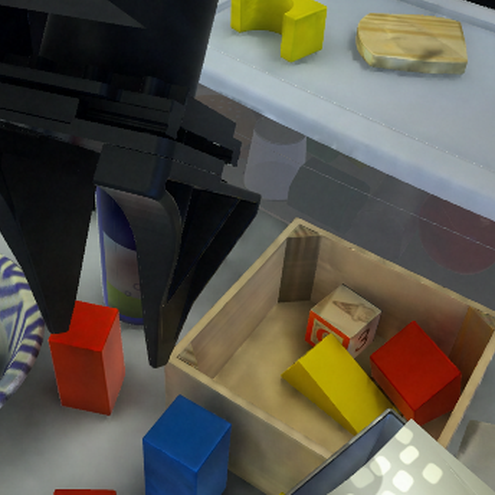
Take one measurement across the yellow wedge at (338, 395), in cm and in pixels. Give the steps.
True size ≈ 3.1 cm
Edges: (322, 409), (365, 374)
Size in the image = sqrt((365 - 322)^2 + (409 - 374)^2) = 55 px
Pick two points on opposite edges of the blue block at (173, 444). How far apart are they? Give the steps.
True size ≈ 4.2 cm
Edges: (142, 444), (230, 444)
Size in the image = 230 - 142 = 88 px
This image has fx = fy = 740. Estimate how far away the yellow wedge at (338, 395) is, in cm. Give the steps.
Distance from the camera = focal length * true size / size in the image = 740 * 3.1 / 55 = 41.7 cm
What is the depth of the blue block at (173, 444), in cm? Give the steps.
Distance from the camera = focal length * true size / size in the image = 740 * 4.2 / 88 = 35.3 cm
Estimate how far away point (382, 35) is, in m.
0.49
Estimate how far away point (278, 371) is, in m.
0.43
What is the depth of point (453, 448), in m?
0.40
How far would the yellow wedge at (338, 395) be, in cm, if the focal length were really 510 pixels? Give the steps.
Distance from the camera = focal length * true size / size in the image = 510 * 3.1 / 55 = 28.7 cm
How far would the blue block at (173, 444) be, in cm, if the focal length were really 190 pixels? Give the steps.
Distance from the camera = focal length * true size / size in the image = 190 * 4.2 / 88 = 9.1 cm
